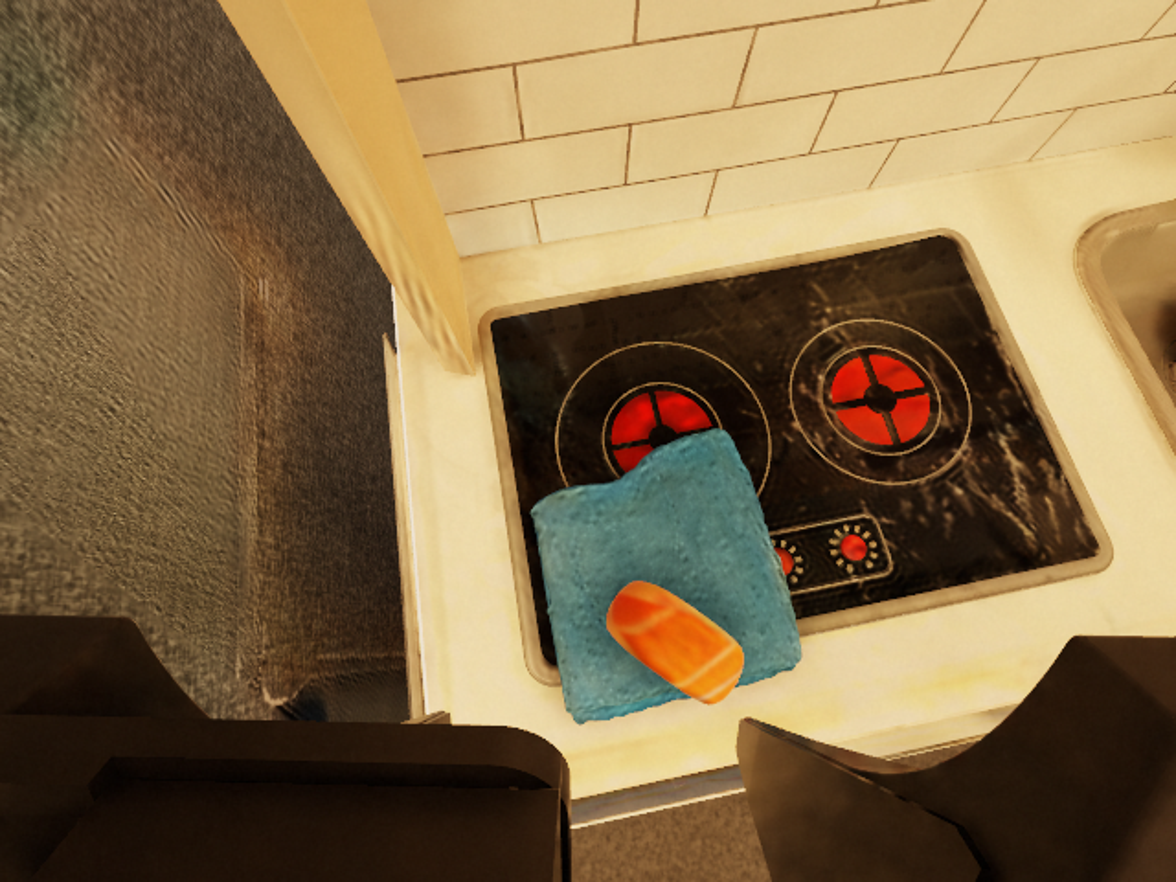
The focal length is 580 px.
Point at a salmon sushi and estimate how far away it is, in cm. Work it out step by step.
Position in the image: (645, 633)
Endpoints: (615, 597), (734, 684)
Size in the image = sqrt((734 - 615)^2 + (684 - 597)^2) = 147 px
Physical size ≈ 5.8 cm
Depth = focal length * physical size / size in the image = 580 * 5.8 / 147 = 22.9 cm
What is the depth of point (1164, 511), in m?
0.279
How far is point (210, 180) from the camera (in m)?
0.433
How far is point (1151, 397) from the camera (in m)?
0.294
